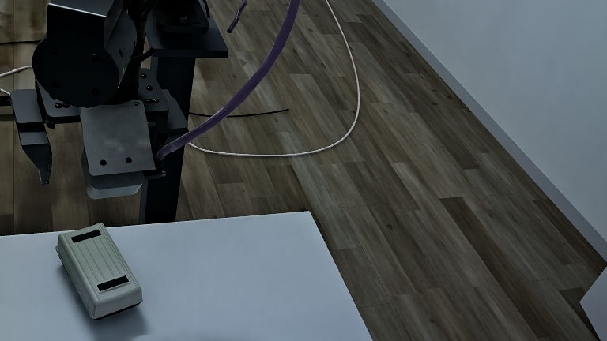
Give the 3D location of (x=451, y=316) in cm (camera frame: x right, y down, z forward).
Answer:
(43.2, 42.7, 179.5)

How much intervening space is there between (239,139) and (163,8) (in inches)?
55.46

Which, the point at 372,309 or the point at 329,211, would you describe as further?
the point at 329,211

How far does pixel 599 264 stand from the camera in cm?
213.1

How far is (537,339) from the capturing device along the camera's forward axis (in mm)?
1801

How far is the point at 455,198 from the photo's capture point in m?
2.248

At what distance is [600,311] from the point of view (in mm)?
1852

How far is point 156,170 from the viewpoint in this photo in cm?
51.1

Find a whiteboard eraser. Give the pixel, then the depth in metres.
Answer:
(102, 299), 0.617 metres

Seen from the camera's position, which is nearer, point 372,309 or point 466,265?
point 372,309

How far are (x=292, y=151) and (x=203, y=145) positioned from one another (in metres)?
0.326

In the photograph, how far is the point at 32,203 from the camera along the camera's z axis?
1.784 m

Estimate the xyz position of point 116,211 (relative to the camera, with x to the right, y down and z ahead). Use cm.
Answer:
(-55.6, 12.1, 183.2)

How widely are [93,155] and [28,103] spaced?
94 millimetres

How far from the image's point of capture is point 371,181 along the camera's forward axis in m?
2.215

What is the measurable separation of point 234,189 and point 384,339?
2.269 ft

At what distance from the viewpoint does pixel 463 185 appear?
2.321 m

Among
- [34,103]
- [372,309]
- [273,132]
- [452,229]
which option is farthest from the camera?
[273,132]
